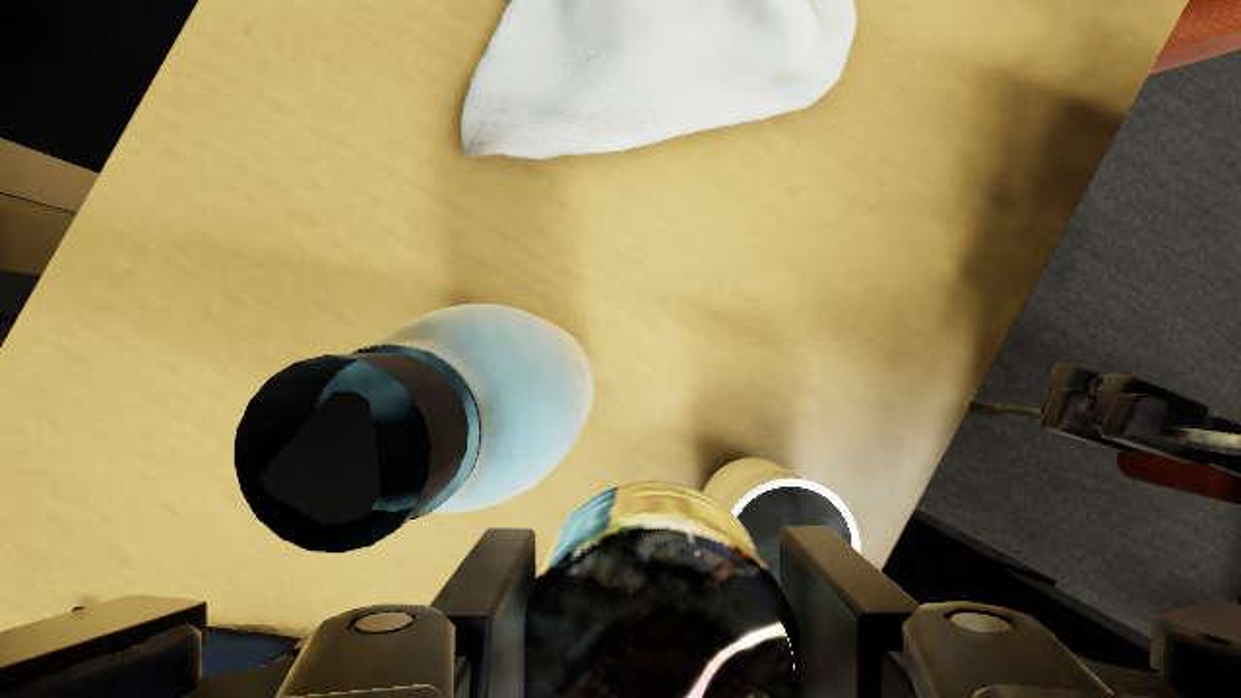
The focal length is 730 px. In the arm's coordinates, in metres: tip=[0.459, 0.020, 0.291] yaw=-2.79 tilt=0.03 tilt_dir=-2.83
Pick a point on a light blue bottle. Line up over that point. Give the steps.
Light blue bottle: pixel (441, 392)
Spot straight below the gripper: (616, 423)
Offset right in the picture ≈ -0.037 m
Offset up in the picture ≈ 0.029 m
Picture right, in the arm's axes = (cos(yaw), sin(yaw)) = (cos(-2.79), sin(-2.79)) = (-0.939, -0.344)
Picture up, in the arm's axes = (-sin(yaw), cos(yaw)) = (0.344, -0.939)
Move = offset right × picture right + offset up × picture up = -0.037 × (-0.939, -0.344) + 0.029 × (0.344, -0.939) = (0.045, -0.015) m
New position = tip + move = (0.459, 0.020) + (0.045, -0.015) = (0.504, 0.005) m
Distance to move = √(0.045² + (-0.015)²) = 0.047 m
Already lined up (within 0.02 m)? 0.047 ≥ 0.02, so no
